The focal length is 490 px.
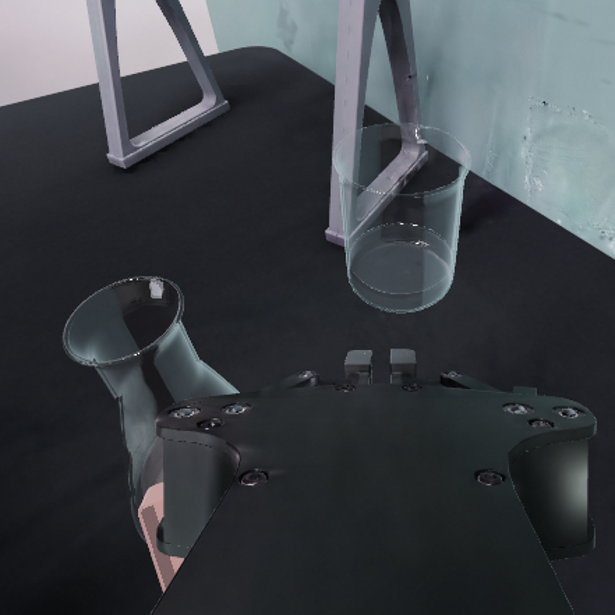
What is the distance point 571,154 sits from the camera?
379 millimetres

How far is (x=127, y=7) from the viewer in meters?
0.960

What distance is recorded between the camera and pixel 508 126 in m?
0.426

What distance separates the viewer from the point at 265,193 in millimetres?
508

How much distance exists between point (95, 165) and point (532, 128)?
0.468 meters

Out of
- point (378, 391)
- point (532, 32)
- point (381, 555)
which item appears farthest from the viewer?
point (532, 32)

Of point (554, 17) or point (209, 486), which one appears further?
point (554, 17)

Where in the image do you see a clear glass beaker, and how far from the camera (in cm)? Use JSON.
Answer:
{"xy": [389, 264], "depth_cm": 33.9}

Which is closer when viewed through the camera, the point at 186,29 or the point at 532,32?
the point at 532,32

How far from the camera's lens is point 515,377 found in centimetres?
33.2

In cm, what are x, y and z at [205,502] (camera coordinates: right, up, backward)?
(-1.8, -3.5, -10.4)

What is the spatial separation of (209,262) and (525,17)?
337 millimetres

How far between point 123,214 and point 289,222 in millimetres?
165

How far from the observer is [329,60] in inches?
26.15

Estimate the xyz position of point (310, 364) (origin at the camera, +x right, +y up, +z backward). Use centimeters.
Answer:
(0.5, -3.8, -36.4)

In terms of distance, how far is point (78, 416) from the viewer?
0.365 meters

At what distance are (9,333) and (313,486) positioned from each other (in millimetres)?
408

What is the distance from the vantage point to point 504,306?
372 millimetres
